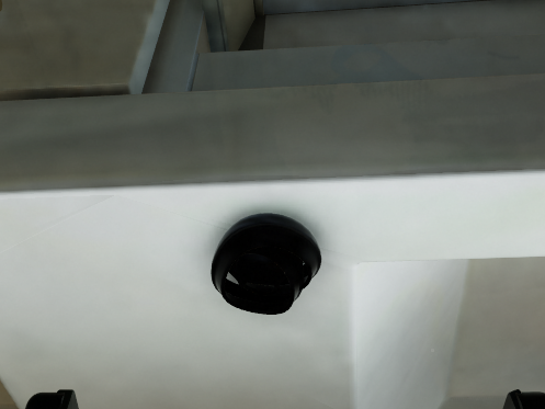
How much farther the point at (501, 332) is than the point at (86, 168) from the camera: 25 centimeters.
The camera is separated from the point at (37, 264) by 31 centimeters.
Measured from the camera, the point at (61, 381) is 38 centimeters away.
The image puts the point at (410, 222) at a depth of 29 centimeters.
